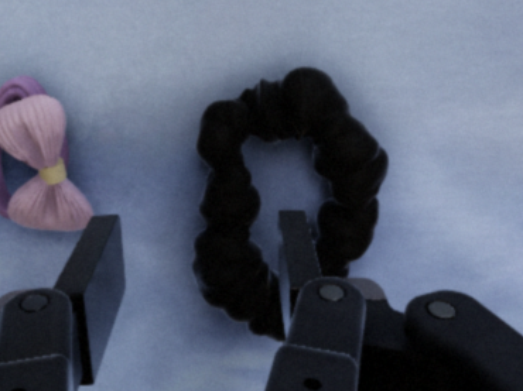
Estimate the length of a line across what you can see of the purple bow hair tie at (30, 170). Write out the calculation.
Actual span ≈ 5.1 cm
Endpoints: (5, 83), (47, 229)
Span in the image = √((47 - 5)² + (229 - 83)²) = 152 px
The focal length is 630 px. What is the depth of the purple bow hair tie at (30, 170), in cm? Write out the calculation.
Depth = focal length · actual span / span in the image = 630 · 5.1 / 152 = 21.1 cm
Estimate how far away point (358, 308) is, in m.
0.11
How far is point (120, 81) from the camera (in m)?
0.22
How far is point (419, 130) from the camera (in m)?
0.22
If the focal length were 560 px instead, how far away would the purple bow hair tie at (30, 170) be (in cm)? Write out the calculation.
Depth = focal length · actual span / span in the image = 560 · 5.1 / 152 = 18.8 cm
